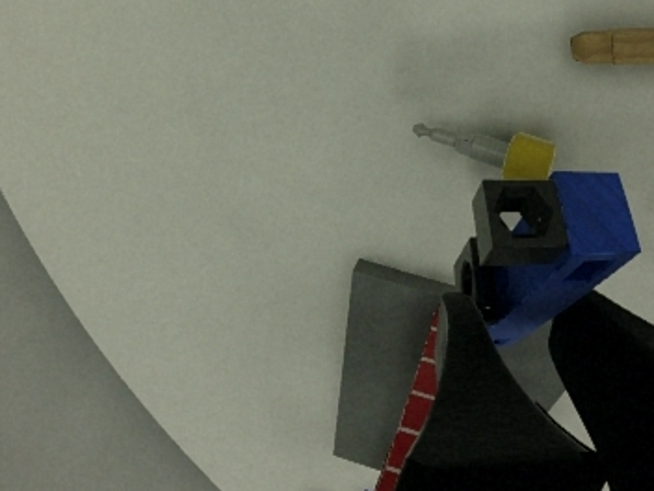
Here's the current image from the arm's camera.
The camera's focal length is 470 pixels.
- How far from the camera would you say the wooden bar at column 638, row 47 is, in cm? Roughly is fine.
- Looks like 11cm.
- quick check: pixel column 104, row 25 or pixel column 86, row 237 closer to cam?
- Pixel column 104, row 25 is nearer the lens.
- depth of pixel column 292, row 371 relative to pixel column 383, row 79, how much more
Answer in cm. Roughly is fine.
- Looks like 15cm.
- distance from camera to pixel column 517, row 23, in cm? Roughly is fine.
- Depth: 12cm.
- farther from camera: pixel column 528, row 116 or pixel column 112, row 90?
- Farther: pixel column 112, row 90
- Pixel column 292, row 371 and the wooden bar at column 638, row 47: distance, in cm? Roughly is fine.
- Just about 27cm.
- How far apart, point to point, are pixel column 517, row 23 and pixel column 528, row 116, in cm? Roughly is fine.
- roughly 3cm
